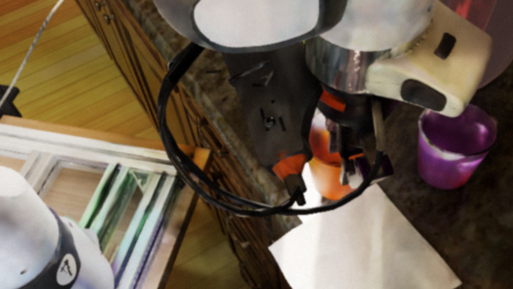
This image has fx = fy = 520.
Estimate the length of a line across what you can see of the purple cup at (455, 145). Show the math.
True size: about 7.9 cm
Edges: (418, 145), (494, 145)
Size in the image = 494 - 418 = 76 px
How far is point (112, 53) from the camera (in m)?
1.895
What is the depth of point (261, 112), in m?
0.378
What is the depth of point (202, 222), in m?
1.700
